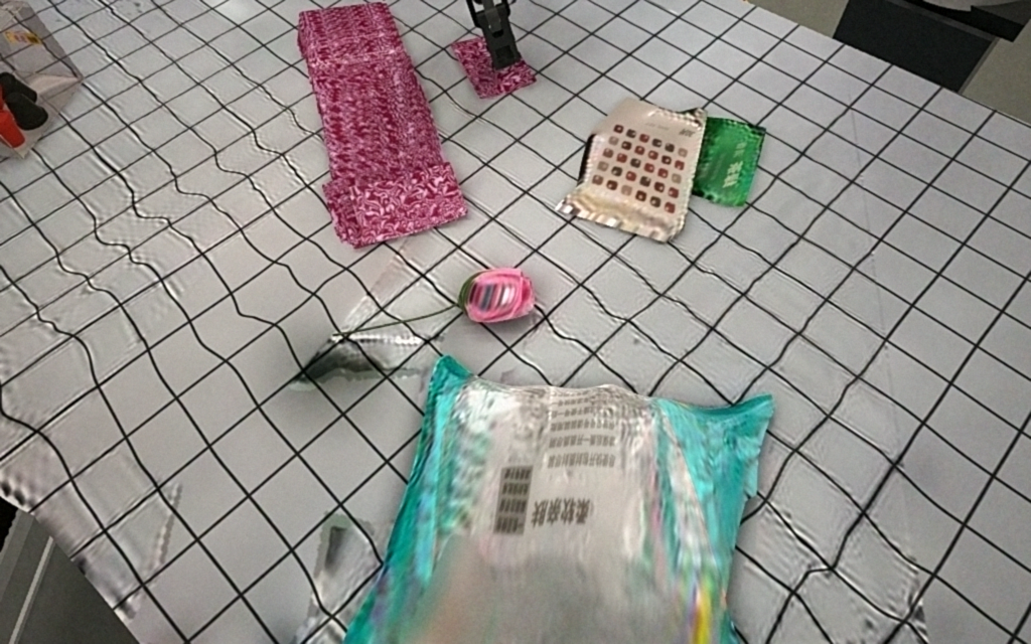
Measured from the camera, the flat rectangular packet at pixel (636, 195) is 524mm away.
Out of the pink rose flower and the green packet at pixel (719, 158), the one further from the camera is the green packet.
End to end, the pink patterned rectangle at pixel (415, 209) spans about 88mm.
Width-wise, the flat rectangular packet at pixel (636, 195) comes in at 97mm.
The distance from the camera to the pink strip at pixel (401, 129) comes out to 574mm.
